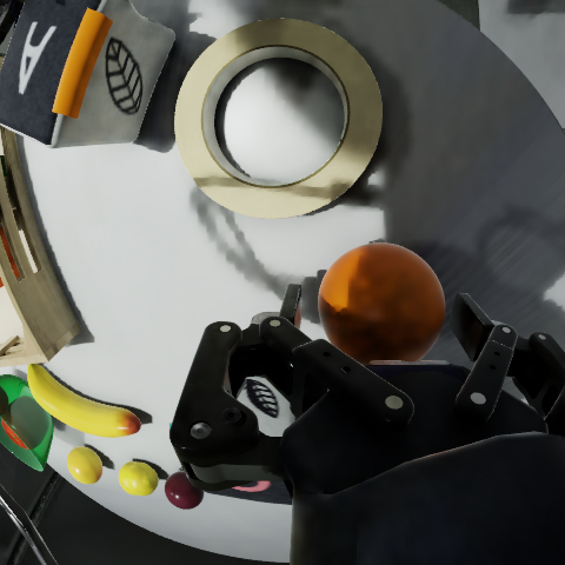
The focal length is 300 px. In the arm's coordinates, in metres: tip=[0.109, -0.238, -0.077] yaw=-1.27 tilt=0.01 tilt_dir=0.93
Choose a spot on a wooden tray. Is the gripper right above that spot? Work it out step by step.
Wooden tray: pixel (1, 332)
Where the gripper would land: (370, 278)
Gap right in the image ≈ -0.437 m
Gap up in the image ≈ -0.098 m
Image right, in the arm's axes = (cos(yaw), sin(yaw)) = (cos(-1.27), sin(-1.27)) = (0.296, -0.955)
Image up, in the arm's axes = (-sin(yaw), cos(yaw)) = (0.955, 0.296)
Move = gap right * image right + gap up * image up = -0.437 * (0.296, -0.955) + (-0.098) * (0.955, 0.296) = (-0.223, 0.388) m
New position = tip + move = (0.109, -0.238) + (-0.223, 0.388) = (-0.114, 0.150) m
Length of the move = sqrt((-0.223)^2 + 0.388^2) = 0.448 m
Lined up (within 0.02 m)? 0.448 >= 0.02, so no
